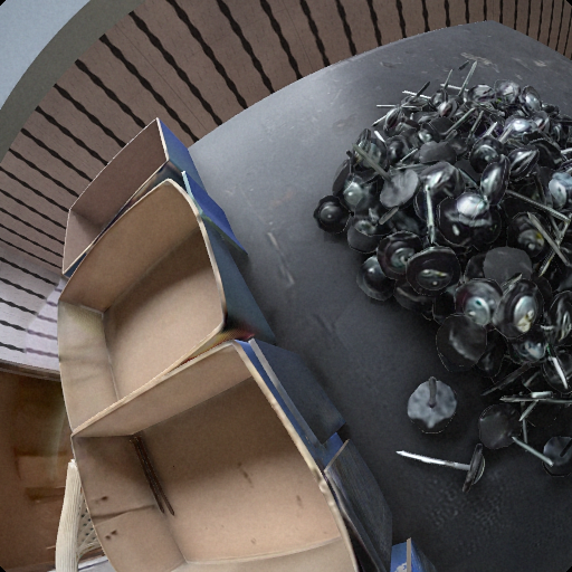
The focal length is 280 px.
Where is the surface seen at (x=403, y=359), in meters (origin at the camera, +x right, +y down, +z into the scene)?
(0.070, 0.043, 0.149)

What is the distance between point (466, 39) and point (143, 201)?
1.502ft

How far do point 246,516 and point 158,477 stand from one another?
86 millimetres

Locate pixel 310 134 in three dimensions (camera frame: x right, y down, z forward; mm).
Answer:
(23, -145, 236)

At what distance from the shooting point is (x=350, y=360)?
0.529 ft

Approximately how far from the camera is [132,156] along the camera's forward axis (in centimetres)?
27.7

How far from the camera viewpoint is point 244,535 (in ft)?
0.45

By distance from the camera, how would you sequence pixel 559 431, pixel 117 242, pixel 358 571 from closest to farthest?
pixel 358 571 → pixel 559 431 → pixel 117 242

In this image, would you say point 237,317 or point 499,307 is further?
point 237,317

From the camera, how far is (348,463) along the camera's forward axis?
11.0cm

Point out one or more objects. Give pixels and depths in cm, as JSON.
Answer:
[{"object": "standing nail", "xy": [429, 412], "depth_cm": 12.3}, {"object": "cardboard box", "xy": [274, 455], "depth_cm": 15.3}, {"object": "roofing nail", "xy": [434, 261], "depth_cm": 10.8}]

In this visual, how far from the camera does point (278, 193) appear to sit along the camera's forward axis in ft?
0.73

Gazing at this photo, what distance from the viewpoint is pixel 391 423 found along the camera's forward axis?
0.457 feet

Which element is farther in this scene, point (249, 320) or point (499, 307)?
point (249, 320)

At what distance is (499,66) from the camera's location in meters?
0.18

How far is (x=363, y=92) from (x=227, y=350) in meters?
0.28

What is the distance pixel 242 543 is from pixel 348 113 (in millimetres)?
377

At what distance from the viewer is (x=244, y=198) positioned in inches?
9.34
